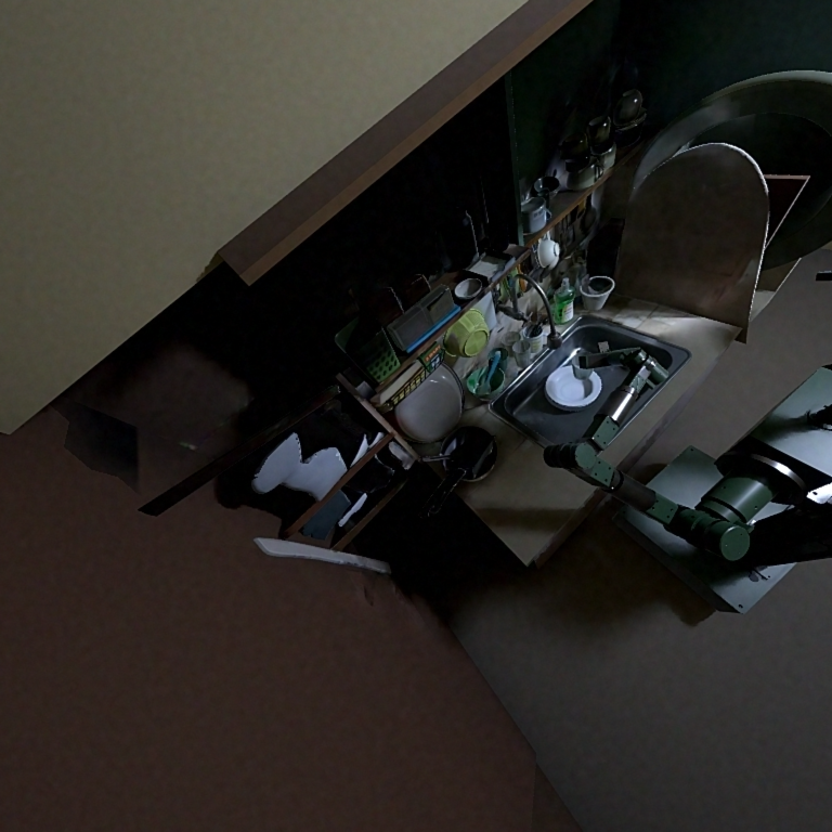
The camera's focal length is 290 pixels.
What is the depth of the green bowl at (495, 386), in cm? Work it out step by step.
Real size ≈ 15.0 cm
Edge pixels: (467, 382), (503, 382)
Size in pixels = 503 - 467 = 36 px
Depth = focal length * real size / size in pixels = 290 * 15.0 / 36 = 120.8 cm
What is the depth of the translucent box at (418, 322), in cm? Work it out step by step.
Real size ≈ 19.9 cm
Edge pixels: (394, 342), (451, 297)
Size in pixels = sqrt((451 - 394)^2 + (342 - 297)^2) = 73 px
Depth = focal length * real size / size in pixels = 290 * 19.9 / 73 = 79.1 cm
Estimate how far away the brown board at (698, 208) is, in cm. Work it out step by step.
Real size ≈ 52.4 cm
Edge pixels: (679, 310), (711, 143)
Size in pixels = sqrt((711 - 679)^2 + (310 - 143)^2) = 170 px
Depth = focal length * real size / size in pixels = 290 * 52.4 / 170 = 89.4 cm
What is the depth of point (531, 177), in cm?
93.6
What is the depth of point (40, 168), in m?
0.418
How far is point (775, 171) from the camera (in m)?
0.839
